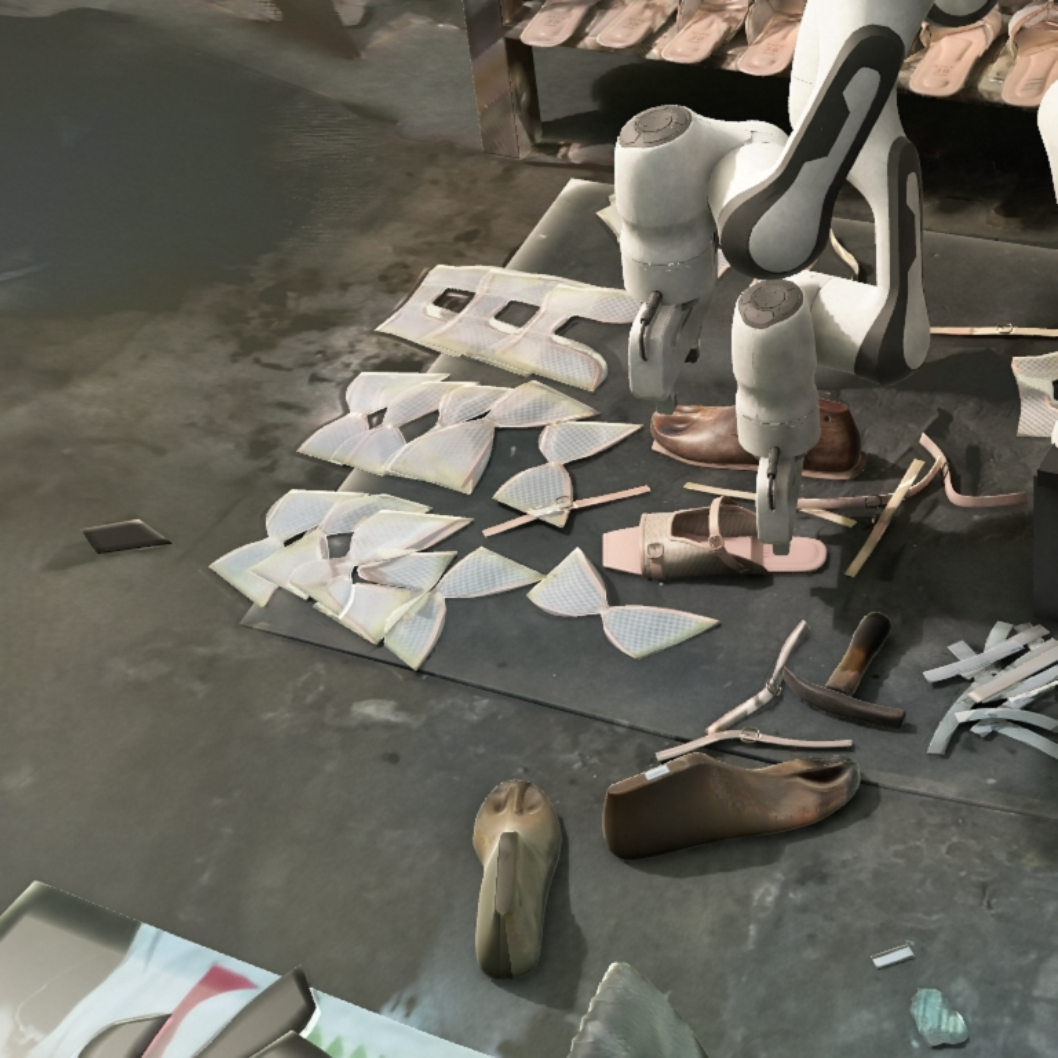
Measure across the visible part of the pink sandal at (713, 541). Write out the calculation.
True size ≈ 8.0 cm
Endpoints: (712, 501), (715, 574)
Apparent size = √((715 − 712)² + (574 − 501)²) = 73 px
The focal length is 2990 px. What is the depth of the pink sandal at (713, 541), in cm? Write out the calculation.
Depth = focal length × true size ÷ apparent size = 2990 × 8.0 ÷ 73 = 327.7 cm
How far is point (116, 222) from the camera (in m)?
4.046
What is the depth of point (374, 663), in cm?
324.1
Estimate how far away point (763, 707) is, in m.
3.111
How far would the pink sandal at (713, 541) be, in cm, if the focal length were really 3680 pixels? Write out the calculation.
Depth = focal length × true size ÷ apparent size = 3680 × 8.0 ÷ 73 = 403.3 cm
